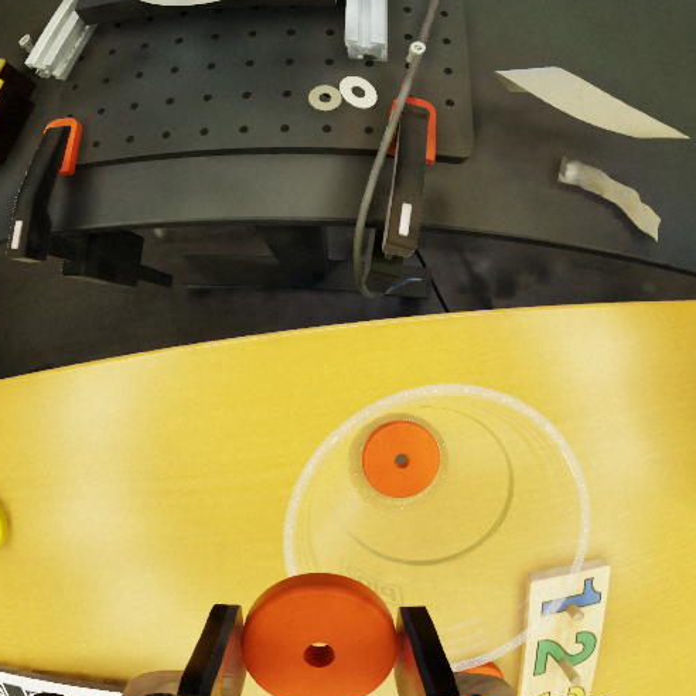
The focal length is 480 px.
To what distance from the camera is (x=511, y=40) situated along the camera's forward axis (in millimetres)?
289

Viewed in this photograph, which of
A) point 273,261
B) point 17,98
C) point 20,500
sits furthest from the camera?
point 273,261

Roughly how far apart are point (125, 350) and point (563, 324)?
121.3 centimetres

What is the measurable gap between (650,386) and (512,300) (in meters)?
1.055

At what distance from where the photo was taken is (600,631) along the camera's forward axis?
0.751 ft

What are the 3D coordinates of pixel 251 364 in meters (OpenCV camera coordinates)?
(-0.048, 0.008, 0.233)

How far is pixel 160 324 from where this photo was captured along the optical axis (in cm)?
121.9

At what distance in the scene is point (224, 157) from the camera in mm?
285

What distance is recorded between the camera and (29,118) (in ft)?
0.916

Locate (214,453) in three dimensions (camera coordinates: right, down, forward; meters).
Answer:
(-0.068, 0.053, 0.233)

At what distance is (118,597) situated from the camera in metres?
0.231

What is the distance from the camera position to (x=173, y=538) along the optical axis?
23.2 centimetres

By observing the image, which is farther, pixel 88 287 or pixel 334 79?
pixel 88 287

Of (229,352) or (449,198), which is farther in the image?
(449,198)

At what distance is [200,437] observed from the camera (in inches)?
9.16

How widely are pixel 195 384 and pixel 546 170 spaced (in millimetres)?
257

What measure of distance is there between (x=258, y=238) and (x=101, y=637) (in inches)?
43.45
